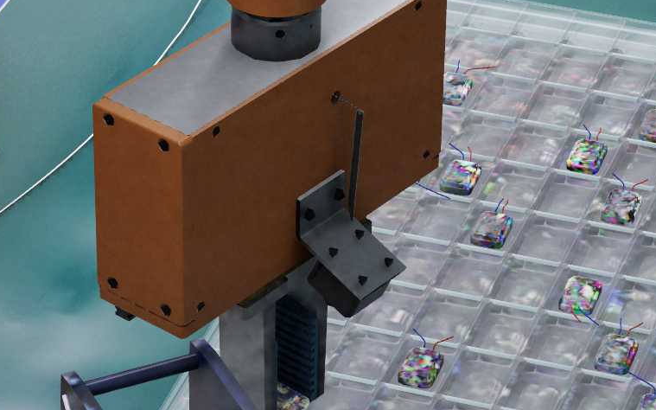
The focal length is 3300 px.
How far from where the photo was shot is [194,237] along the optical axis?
120.9 centimetres

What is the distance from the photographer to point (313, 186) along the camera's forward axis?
49.63 inches

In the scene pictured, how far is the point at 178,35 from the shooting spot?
1637mm

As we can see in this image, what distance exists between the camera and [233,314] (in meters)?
1.267

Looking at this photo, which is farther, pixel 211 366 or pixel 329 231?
pixel 329 231

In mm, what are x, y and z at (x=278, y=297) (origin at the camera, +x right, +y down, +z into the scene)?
(-19, 36, 1276)

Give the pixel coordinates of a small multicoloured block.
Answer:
(655,129)

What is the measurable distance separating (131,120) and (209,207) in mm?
45

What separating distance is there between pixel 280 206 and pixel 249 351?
0.262ft

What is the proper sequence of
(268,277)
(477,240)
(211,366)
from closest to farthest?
(211,366)
(268,277)
(477,240)

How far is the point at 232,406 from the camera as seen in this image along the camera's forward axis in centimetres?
114.6

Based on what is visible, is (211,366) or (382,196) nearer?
(211,366)

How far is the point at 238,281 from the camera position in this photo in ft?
4.079

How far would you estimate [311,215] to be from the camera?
1259mm

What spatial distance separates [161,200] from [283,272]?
90 mm

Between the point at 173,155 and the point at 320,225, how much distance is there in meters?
0.102

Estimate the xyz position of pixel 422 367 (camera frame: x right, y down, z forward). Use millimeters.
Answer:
(39, 67, 1373)

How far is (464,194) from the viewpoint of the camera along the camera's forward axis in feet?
4.885

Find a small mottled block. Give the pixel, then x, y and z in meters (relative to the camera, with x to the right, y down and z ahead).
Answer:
(623, 214), at (0.132, 0.004, 1.470)

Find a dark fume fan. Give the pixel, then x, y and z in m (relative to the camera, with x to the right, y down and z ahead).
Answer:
[219, 409], at (-0.038, 0.072, 1.160)
